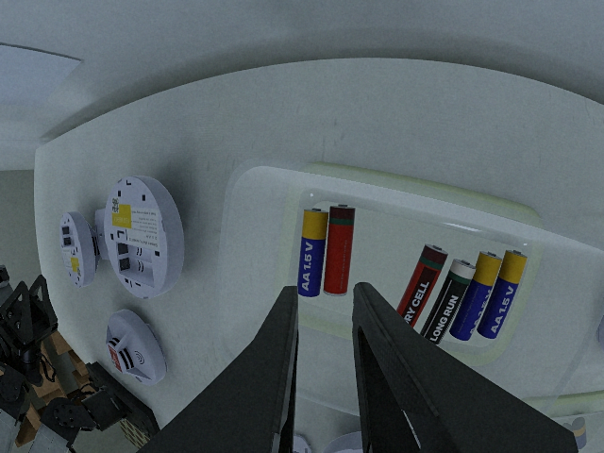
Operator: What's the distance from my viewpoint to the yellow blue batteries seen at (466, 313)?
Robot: 11.4 centimeters.
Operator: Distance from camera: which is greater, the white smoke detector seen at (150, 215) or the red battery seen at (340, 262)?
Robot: The white smoke detector.
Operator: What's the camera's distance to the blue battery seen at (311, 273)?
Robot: 14.2 centimeters.
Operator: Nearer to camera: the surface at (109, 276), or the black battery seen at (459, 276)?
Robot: The black battery seen at (459, 276).
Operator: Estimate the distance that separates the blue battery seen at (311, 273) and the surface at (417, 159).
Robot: 8.7 centimeters.
